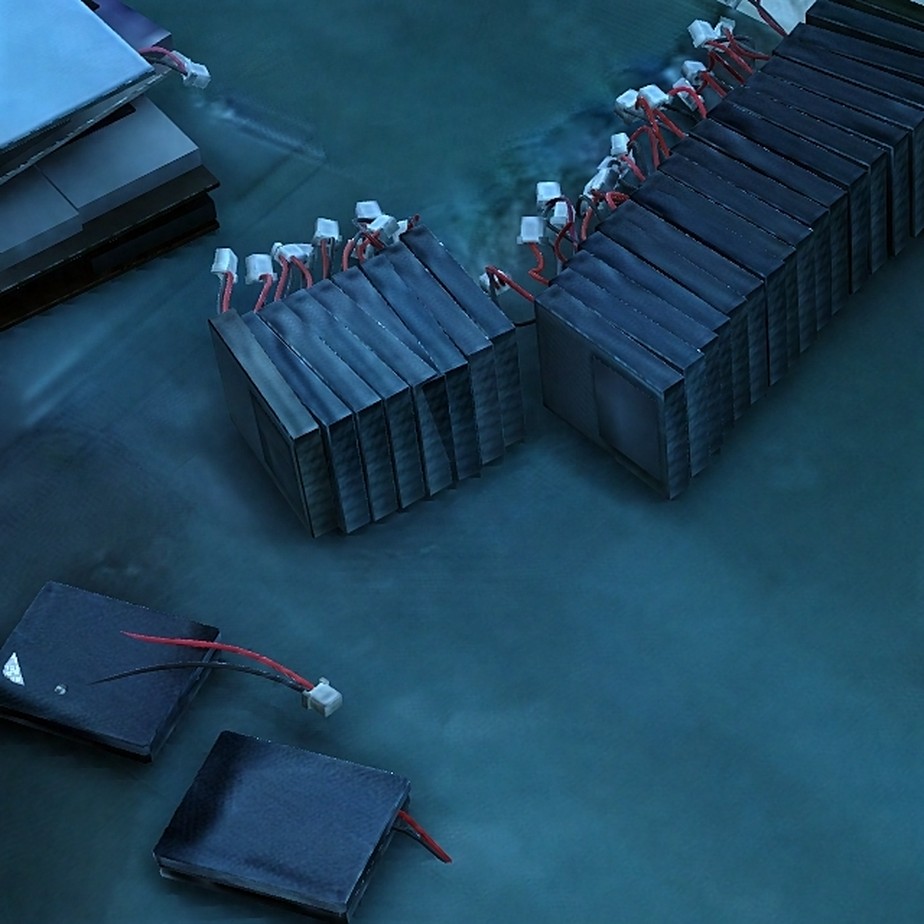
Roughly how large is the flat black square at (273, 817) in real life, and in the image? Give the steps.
Real size ≈ 3.2 cm
Edge pixels: (186, 794), (381, 847)
Size in the image = √((381 - 186)² + (847 - 794)²) = 202 px
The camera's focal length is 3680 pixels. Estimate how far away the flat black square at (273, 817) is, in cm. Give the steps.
Depth = focal length × real size / size in the image = 3680 × 3.2 / 202 = 58.3 cm
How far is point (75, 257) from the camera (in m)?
0.633
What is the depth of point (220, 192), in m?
0.655
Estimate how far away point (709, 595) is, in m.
0.577
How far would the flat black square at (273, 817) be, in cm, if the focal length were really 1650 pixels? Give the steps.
Depth = focal length × real size / size in the image = 1650 × 3.2 / 202 = 26.1 cm
